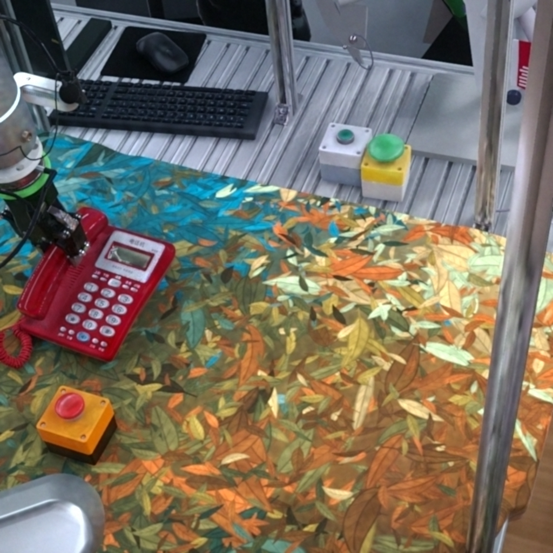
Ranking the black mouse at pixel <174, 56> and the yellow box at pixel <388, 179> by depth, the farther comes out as the black mouse.
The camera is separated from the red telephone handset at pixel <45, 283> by 1.48 meters.
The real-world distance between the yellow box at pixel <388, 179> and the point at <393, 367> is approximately 0.33 meters.
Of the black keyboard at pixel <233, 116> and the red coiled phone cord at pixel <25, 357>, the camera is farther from the black keyboard.
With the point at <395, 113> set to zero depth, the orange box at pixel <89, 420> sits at -0.46 meters.
